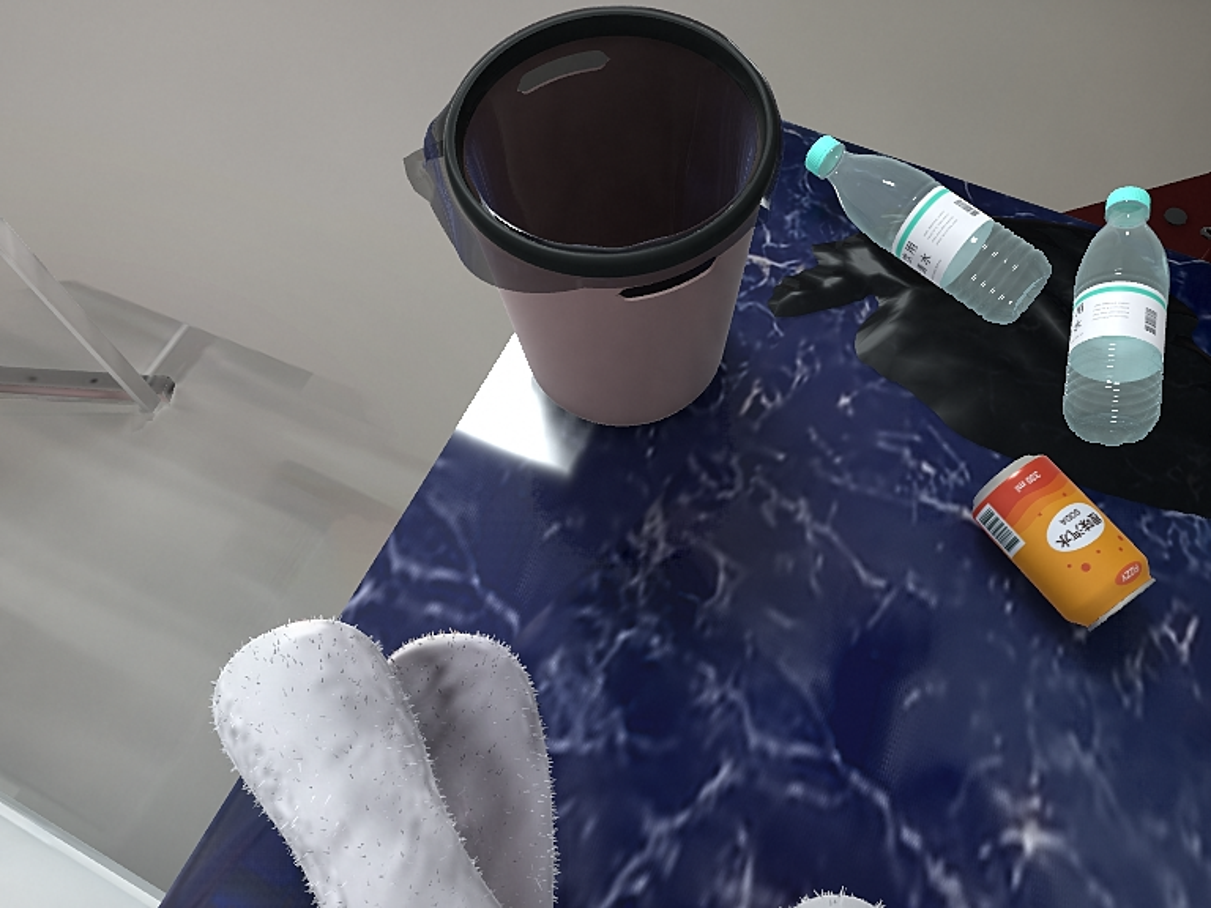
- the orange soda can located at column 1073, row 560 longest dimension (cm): 11.5
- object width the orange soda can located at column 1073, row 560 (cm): 6.4
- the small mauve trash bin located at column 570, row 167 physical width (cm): 20.0
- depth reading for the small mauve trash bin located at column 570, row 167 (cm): 76.9
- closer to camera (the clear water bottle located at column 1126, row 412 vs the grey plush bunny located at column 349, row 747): grey plush bunny
